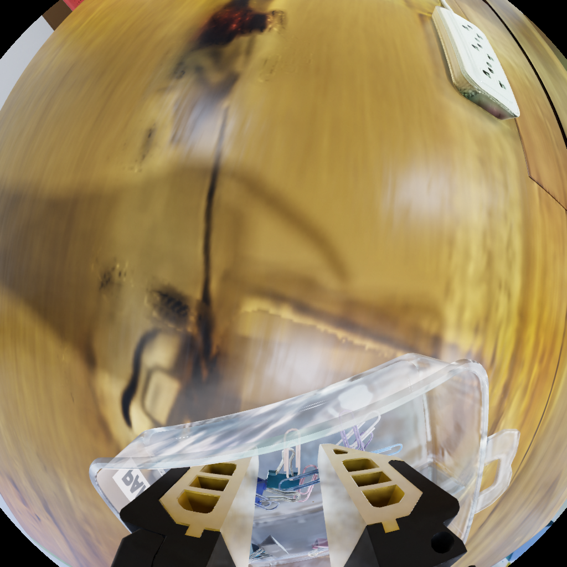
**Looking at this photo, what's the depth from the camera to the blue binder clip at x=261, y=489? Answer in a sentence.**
From where the picture was taken, the blue binder clip at x=261, y=489 is about 89 millimeters away.

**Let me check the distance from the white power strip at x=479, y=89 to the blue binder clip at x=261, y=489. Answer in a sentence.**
As the crow flies, the white power strip at x=479, y=89 to the blue binder clip at x=261, y=489 is 263 millimeters.

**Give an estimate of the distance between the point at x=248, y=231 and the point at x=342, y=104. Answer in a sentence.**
A straight line from the point at x=248, y=231 to the point at x=342, y=104 would be 83 millimeters long.

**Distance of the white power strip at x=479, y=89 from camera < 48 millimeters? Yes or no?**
no

